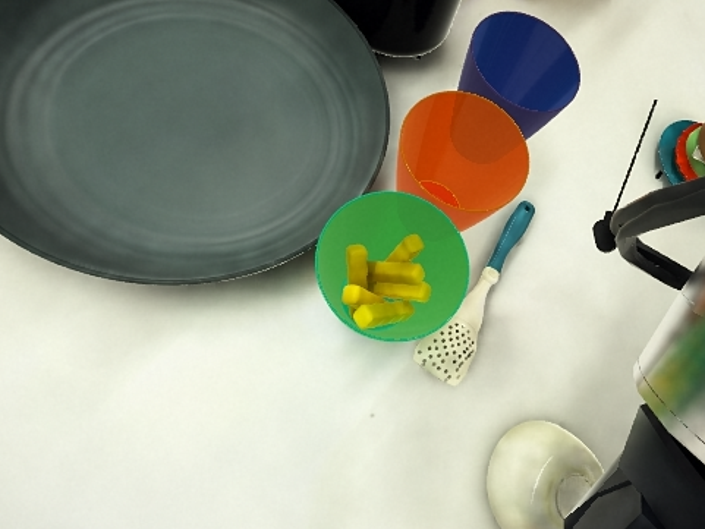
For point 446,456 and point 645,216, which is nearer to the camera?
point 645,216

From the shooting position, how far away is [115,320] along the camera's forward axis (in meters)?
0.234

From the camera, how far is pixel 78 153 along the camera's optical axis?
0.846 ft

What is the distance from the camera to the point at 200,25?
29.7 centimetres

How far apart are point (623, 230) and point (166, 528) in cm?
26.0

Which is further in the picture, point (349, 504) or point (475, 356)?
point (475, 356)

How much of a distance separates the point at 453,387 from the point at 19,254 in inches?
10.88

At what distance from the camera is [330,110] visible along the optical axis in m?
0.283

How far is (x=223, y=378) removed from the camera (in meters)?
0.225

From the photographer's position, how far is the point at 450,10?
0.271m

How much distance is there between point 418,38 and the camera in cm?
27.9

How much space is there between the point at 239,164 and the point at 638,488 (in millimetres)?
267

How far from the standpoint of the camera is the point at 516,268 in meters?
0.259

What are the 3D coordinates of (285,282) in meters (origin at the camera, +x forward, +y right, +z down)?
(0.246, -0.039, 0.014)

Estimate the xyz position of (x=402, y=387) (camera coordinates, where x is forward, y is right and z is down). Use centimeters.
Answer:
(22.7, 3.8, 8.5)

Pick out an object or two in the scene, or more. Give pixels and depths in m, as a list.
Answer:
- large grey round plate (280,93): 0.284 m
- orange cup (487,167): 0.233 m
- slotted utensil (471,312): 0.235 m
- toy fry (425,293): 0.205 m

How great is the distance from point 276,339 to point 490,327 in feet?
0.493

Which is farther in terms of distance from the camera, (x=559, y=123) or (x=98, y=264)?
(x=559, y=123)
